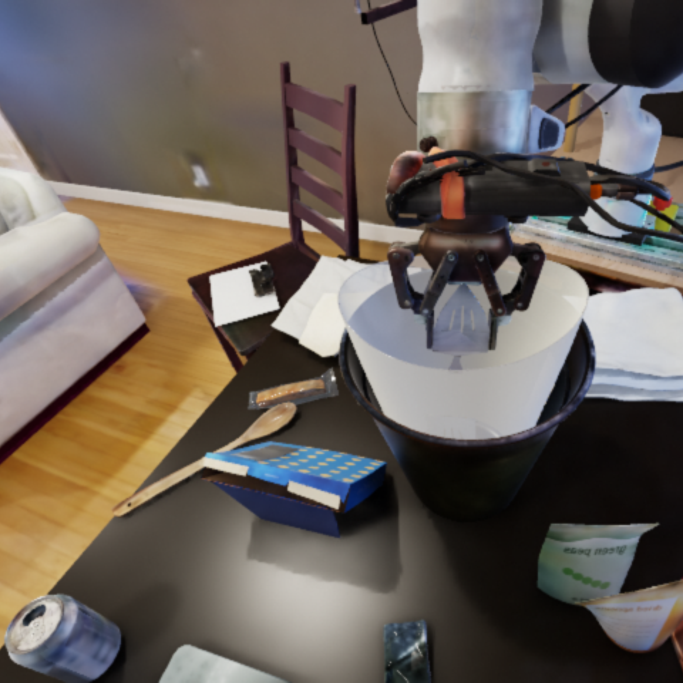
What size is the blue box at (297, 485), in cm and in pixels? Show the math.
Actual span ≈ 20.7 cm
Endpoints: (199, 463), (362, 500)
Span in pixels = √((362 - 199)² + (500 - 463)²) = 167 px
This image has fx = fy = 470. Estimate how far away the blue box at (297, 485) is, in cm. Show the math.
Distance = focal length × actual span / span in pixels = 470 × 20.7 / 167 = 58.3 cm
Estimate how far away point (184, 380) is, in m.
1.958
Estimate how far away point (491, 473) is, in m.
0.494
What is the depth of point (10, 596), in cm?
136.8
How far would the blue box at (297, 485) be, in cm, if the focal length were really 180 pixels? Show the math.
Distance = focal length × actual span / span in pixels = 180 × 20.7 / 167 = 22.3 cm
